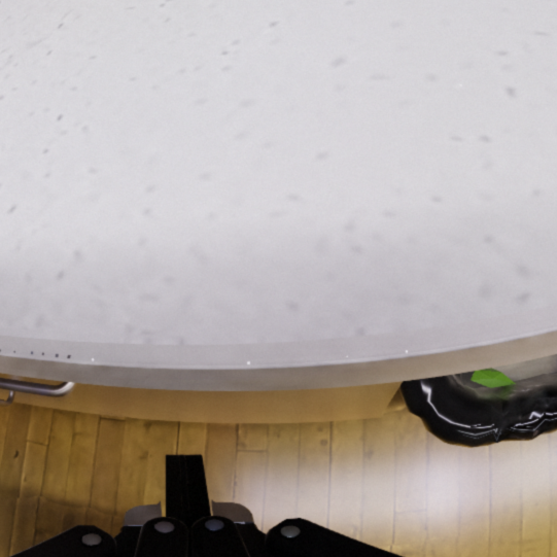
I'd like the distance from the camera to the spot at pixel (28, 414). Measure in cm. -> Approx. 100.4 cm
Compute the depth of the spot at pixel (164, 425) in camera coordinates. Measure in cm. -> Approx. 96.1 cm
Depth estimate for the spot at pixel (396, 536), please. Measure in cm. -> Approx. 82.1 cm
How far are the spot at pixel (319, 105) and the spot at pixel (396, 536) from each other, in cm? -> Approx. 90.5 cm
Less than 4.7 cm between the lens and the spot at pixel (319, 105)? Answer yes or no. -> No
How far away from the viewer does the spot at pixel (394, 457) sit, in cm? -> Approx. 87.4 cm
